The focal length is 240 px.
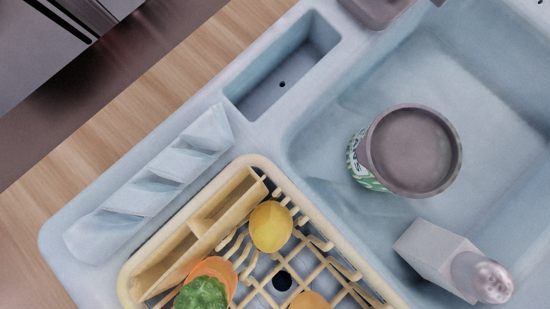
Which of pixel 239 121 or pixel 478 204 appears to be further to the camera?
pixel 478 204

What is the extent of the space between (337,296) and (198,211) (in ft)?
0.439

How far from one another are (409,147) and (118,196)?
19.2cm

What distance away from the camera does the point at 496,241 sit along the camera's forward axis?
182 mm

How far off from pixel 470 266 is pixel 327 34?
0.182 meters

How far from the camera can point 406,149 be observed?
16.4cm

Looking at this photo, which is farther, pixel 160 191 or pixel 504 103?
pixel 504 103

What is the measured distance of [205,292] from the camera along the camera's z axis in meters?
0.145

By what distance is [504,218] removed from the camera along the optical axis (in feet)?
0.632

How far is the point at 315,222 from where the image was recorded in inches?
5.97

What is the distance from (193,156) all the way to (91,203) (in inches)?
3.29

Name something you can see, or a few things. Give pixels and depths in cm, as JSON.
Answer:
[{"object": "yellow dish rack", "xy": [217, 202], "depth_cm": 18.8}, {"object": "white salt shaker", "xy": [432, 250], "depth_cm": 17.1}]

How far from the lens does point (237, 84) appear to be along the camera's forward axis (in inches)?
7.17

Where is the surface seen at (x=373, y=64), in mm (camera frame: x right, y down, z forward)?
(90, -84, 213)

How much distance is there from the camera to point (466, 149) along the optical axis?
0.703 ft

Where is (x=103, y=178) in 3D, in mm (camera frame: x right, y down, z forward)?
(-120, 16, 167)

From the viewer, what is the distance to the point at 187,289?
0.146 meters

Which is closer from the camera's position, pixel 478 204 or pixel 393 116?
pixel 393 116
